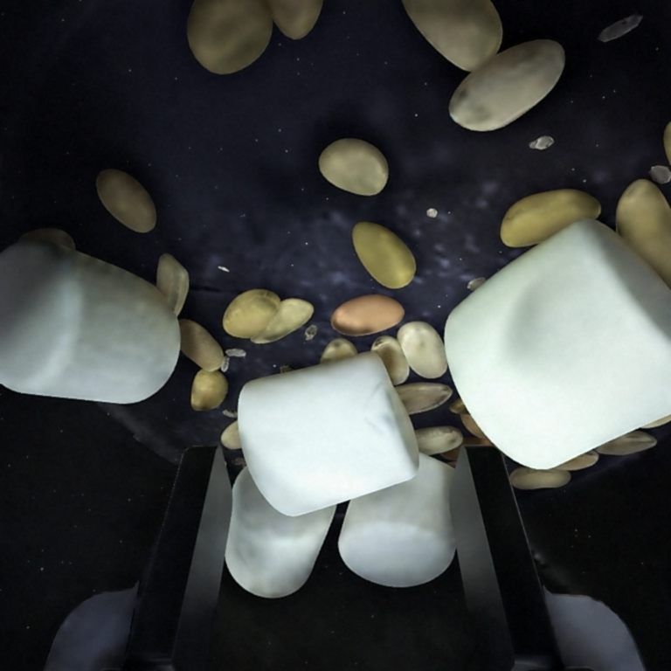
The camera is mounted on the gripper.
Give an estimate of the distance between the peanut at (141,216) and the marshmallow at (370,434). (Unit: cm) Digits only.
5.7
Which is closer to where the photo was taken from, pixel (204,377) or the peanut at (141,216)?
peanut at (141,216)
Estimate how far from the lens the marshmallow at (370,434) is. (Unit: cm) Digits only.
9.0
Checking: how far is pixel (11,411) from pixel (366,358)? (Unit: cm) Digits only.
7.9
